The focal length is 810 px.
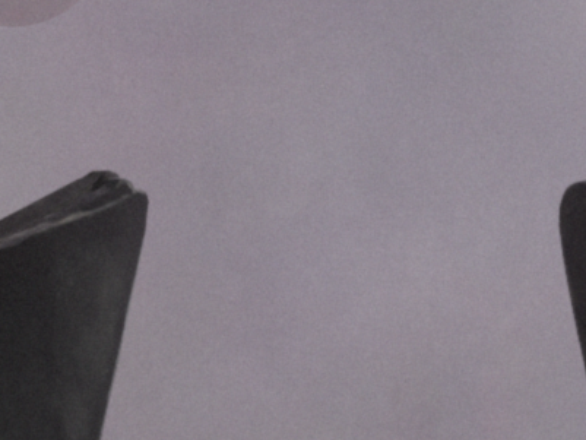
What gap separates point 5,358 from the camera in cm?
10.0

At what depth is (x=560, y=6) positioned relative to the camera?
24.41 inches

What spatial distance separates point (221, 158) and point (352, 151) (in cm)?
10.1

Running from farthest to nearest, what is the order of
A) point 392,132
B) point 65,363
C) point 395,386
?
point 392,132, point 395,386, point 65,363

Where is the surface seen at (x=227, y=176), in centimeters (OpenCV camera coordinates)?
(-5.0, -3.3, 62.0)

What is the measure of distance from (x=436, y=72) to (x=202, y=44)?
0.610ft

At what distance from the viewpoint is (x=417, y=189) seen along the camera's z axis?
60.2cm

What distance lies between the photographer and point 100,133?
0.64 meters

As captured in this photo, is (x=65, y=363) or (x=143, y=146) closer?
(x=65, y=363)

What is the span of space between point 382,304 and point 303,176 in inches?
4.49

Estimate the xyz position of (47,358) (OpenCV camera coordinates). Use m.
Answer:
(-0.034, 0.019, 0.113)

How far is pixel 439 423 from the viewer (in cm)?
56.3

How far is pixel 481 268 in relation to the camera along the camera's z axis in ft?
1.91

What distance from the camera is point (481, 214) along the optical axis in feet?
1.94

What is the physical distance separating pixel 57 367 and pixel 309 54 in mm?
542

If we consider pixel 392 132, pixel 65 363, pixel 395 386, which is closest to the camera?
pixel 65 363

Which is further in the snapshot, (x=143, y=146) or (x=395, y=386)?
(x=143, y=146)

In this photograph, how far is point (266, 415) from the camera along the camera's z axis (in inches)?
22.73

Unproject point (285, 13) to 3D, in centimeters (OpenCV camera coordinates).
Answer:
(-0.6, -16.4, 64.5)

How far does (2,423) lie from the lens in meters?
0.10

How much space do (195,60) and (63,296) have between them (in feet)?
1.79

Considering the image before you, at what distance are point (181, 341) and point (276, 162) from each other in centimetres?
15.1

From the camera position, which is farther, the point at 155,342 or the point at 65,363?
the point at 155,342
